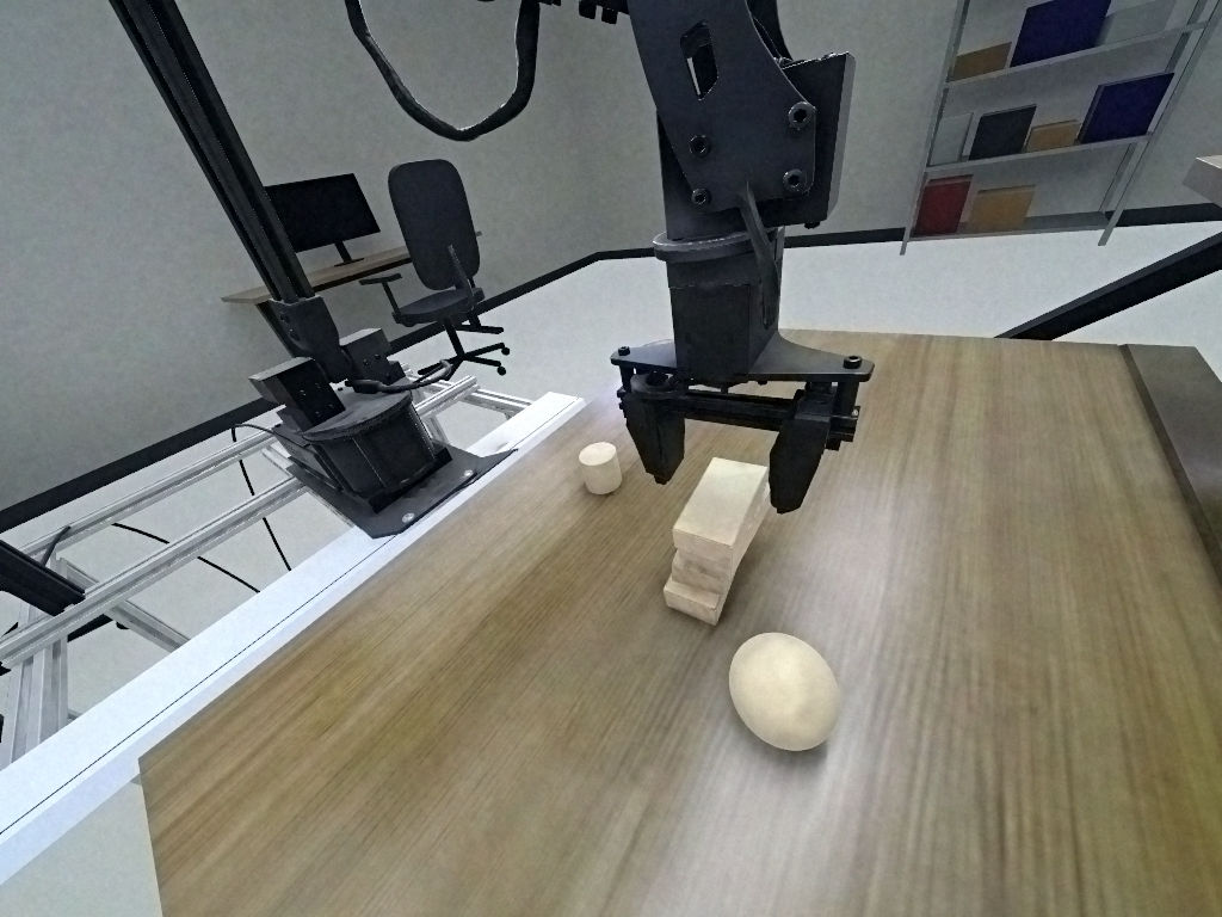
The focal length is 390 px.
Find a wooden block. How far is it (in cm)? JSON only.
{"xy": [722, 512], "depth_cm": 19.2}
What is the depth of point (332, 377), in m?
0.32
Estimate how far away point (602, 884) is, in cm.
14.1
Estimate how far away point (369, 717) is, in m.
0.20
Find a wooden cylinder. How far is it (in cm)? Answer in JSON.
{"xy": [598, 454], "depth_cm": 30.1}
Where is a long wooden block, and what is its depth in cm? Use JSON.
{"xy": [684, 601], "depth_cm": 20.8}
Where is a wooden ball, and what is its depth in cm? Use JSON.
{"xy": [763, 685], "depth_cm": 14.7}
